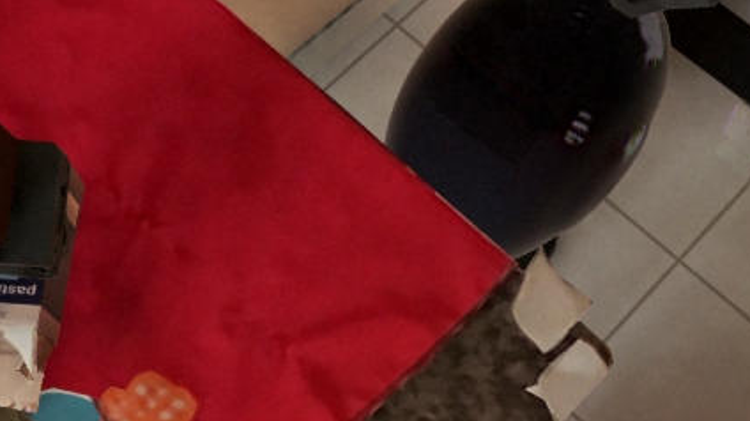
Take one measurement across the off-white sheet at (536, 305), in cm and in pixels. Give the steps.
Physical span ≈ 4.9 cm
Edge pixels: (514, 327), (564, 278)
Span in the image = sqrt((564 - 514)^2 + (327 - 278)^2) = 70 px
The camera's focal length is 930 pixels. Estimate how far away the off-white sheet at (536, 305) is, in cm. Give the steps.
Distance from the camera = focal length * physical span / span in the image = 930 * 4.9 / 70 = 65.1 cm
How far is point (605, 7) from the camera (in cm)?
95.3
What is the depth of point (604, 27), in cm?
94.7
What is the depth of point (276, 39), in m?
1.38
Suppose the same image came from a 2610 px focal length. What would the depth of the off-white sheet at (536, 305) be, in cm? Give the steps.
Distance from the camera = focal length * physical span / span in the image = 2610 * 4.9 / 70 = 182.7 cm
